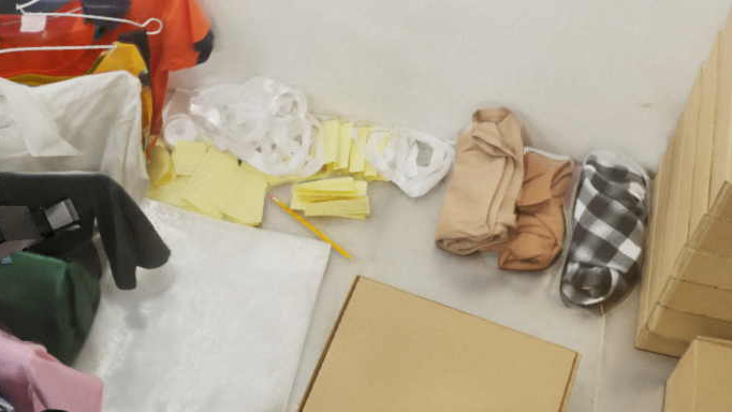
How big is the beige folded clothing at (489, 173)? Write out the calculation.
Real size ≈ 26.1 cm
Edges: (469, 256), (507, 106)
Size in the image = sqrt((507 - 469)^2 + (256 - 106)^2) = 155 px
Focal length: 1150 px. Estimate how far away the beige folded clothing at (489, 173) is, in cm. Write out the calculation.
Distance from the camera = focal length * real size / size in the image = 1150 * 26.1 / 155 = 193.6 cm
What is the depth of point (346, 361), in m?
1.742
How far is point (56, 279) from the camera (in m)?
1.583
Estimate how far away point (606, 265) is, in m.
1.876
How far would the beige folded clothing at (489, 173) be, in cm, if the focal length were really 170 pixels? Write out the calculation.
Distance from the camera = focal length * real size / size in the image = 170 * 26.1 / 155 = 28.6 cm
